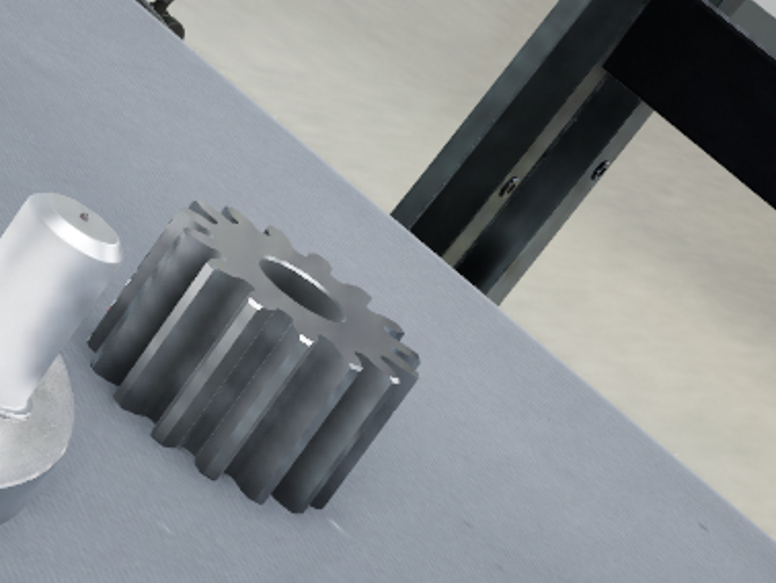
Test: the metal gear width greater than 0.09 m? Return a boolean.
False
Depth of the metal gear from the viewer? I need it in m. Just the number.
0.495
